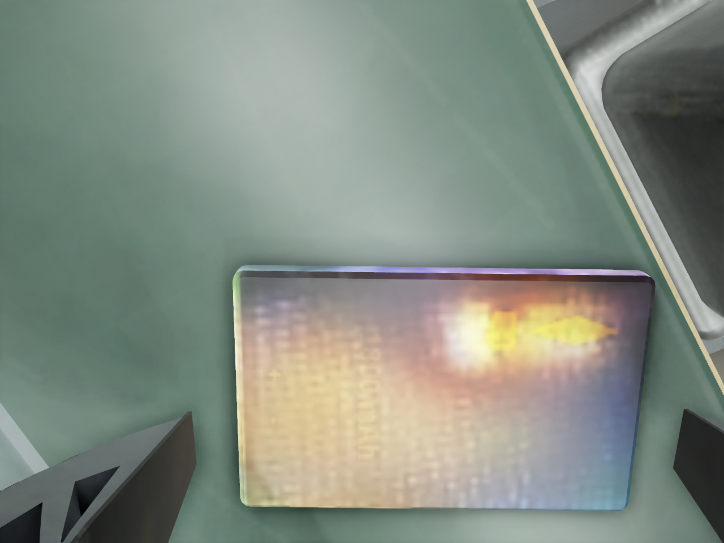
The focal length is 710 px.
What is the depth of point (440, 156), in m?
0.12
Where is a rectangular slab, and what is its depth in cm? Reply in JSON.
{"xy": [479, 346], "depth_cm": 11.9}
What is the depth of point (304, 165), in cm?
11.7
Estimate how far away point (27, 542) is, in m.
0.09
